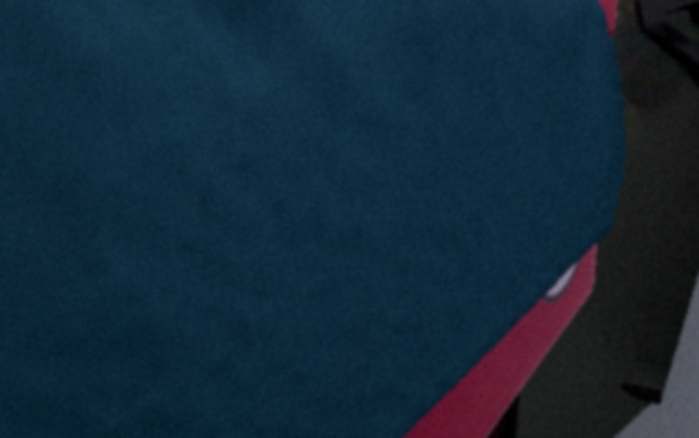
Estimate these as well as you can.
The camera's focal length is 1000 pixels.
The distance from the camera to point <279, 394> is 16.3 centimeters.
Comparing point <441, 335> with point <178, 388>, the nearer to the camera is point <178, 388>.
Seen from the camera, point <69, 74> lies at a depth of 10.5 centimeters.
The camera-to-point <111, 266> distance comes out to 11.6 centimeters.
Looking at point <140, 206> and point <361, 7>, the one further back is point <361, 7>.
